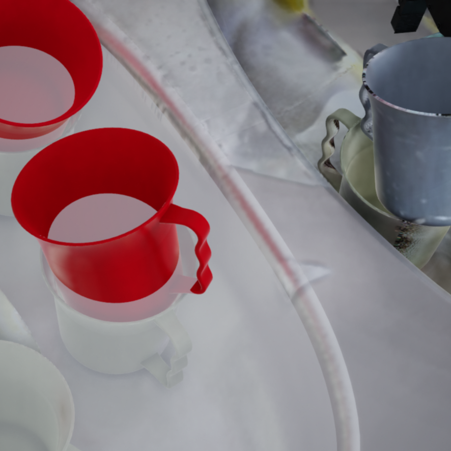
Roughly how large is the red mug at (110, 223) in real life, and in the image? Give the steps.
Real size ~ 9.8 cm
Edges: (100, 128), (120, 303)
Size in pixels = sqrt((120 - 100)**2 + (303 - 128)**2) = 176 px
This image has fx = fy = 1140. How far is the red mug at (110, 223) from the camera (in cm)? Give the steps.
Distance = focal length * real size / size in pixels = 1140 * 9.8 / 176 = 63.5 cm
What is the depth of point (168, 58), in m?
0.689
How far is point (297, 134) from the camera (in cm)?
80.4
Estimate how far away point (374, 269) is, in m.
0.618
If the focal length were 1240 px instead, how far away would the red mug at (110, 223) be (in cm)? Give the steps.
Distance = focal length * real size / size in pixels = 1240 * 9.8 / 176 = 69.0 cm
